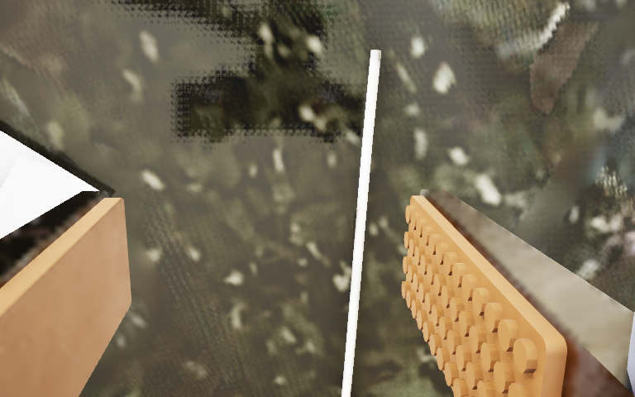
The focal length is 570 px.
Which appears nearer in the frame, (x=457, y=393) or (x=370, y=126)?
(x=457, y=393)

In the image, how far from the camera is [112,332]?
0.09 m

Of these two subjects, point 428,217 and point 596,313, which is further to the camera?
point 428,217

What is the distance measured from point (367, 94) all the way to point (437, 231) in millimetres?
111

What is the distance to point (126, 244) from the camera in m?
0.10

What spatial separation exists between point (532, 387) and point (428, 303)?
3.3cm

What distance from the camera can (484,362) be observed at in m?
0.06

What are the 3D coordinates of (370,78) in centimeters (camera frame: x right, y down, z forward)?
(1.7, -3.9, 18.7)

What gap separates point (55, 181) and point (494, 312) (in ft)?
0.53

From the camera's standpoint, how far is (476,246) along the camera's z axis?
0.07m

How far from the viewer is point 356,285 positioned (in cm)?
20.5

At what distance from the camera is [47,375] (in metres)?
0.07

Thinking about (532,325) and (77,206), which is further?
(77,206)

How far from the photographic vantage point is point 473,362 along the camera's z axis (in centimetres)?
6.8

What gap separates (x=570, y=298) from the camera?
0.06 meters

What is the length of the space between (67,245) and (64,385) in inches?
0.69

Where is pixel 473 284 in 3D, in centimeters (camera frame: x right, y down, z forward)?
(1.9, 1.0, 6.8)
